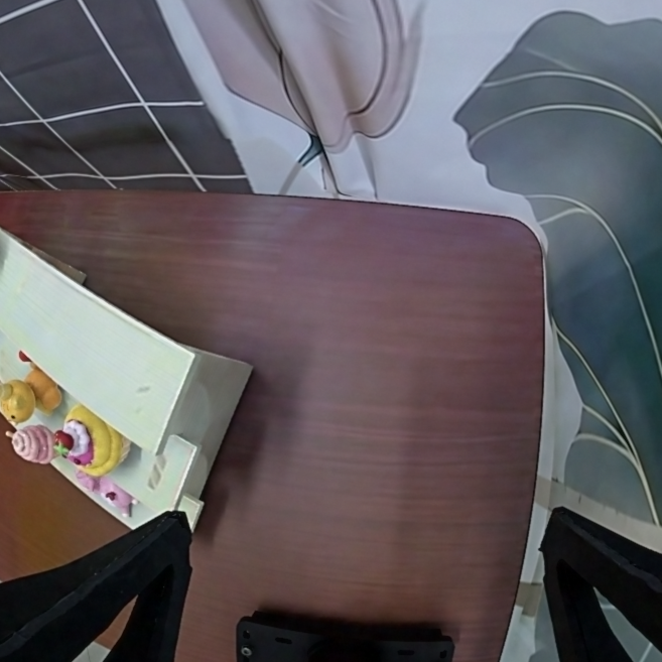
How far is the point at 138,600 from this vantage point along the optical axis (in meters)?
0.07

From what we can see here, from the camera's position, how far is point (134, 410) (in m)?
0.21

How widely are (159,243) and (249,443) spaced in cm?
24.1

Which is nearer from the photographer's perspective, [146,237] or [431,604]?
[431,604]

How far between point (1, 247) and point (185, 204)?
222 millimetres

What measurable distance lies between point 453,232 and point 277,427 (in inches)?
10.37

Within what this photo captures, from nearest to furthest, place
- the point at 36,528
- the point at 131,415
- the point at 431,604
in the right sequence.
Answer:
the point at 131,415
the point at 431,604
the point at 36,528

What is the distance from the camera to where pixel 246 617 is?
11.86 inches

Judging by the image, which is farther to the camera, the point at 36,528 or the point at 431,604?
the point at 36,528

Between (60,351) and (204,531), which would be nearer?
(60,351)

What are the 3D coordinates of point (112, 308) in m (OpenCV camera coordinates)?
(-0.137, -0.009, 0.219)

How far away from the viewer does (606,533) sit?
0.06m

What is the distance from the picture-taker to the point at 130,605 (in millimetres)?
347

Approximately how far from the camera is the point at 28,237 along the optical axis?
438 millimetres

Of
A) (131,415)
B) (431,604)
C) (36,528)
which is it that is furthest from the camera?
(36,528)

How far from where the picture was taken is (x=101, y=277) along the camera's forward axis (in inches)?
16.23

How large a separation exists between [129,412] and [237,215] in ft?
0.87

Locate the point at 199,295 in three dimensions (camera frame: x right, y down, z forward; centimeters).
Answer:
(-13.9, -3.4, 39.6)

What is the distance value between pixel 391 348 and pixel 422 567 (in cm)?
22.4

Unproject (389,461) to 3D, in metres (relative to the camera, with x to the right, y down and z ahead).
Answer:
(0.052, 0.124, 0.351)

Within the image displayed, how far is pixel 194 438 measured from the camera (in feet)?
0.98

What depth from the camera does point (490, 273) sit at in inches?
14.54

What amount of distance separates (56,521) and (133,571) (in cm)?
47.6
